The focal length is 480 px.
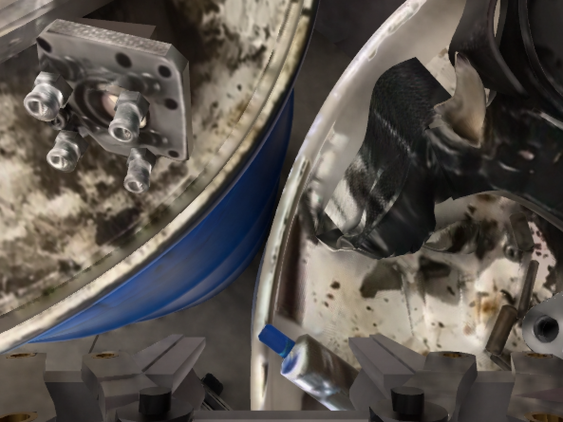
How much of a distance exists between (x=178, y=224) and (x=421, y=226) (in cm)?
13.0

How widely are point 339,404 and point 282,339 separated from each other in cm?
4.2

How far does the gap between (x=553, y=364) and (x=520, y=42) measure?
0.187 metres

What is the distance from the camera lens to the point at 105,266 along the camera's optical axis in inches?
11.01

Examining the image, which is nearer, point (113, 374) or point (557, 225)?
point (113, 374)

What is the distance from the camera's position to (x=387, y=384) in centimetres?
11.7

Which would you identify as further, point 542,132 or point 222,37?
point 222,37

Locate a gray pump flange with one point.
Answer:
(122,96)

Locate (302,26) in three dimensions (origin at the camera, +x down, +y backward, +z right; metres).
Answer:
(-0.113, -0.293, 0.013)

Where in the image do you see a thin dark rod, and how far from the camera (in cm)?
(533,266), 28.5 cm

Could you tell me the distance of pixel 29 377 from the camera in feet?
0.290

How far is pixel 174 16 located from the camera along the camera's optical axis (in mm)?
305

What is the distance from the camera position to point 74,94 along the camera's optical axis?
0.786 feet

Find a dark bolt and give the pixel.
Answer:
(497, 341)

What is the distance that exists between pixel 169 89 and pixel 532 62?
0.174m

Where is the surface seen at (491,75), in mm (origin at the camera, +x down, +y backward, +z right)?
(-66, -234, 102)

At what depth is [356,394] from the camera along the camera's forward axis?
0.525ft

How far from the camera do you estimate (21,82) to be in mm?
293

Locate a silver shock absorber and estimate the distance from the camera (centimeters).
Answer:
(323, 384), 24.0 centimeters

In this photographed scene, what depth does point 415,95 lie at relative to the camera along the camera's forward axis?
0.854 ft

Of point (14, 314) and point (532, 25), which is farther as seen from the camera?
point (14, 314)
